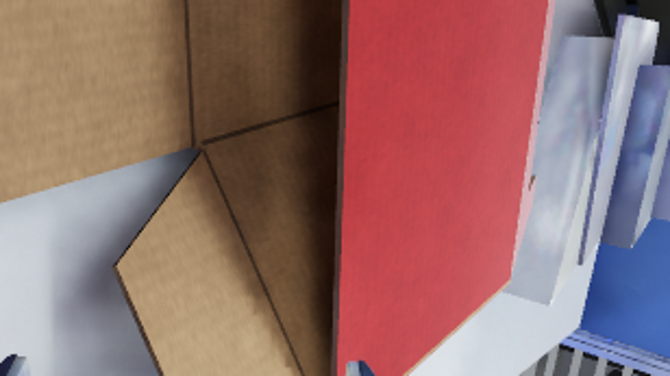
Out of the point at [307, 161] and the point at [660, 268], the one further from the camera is the point at [660, 268].
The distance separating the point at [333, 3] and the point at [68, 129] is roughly 14.3 cm.
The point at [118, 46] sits 20.2 cm from the camera.
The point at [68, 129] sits 19.2 cm from the camera.
